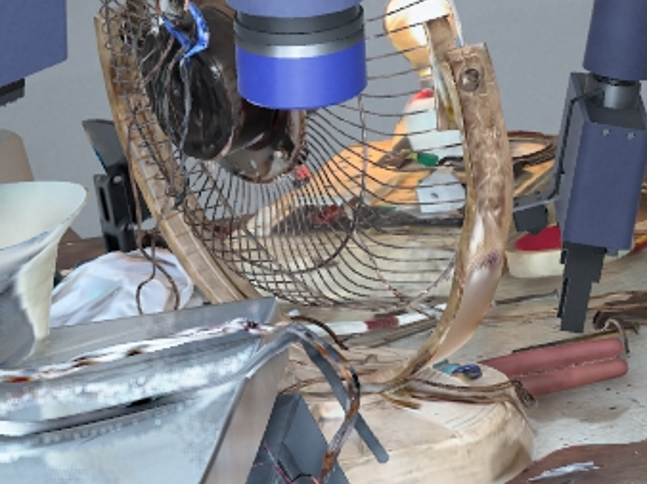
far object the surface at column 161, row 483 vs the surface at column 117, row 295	The surface at column 117, row 295.
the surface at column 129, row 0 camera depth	3.0 m.
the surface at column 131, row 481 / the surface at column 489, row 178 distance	0.4 m.
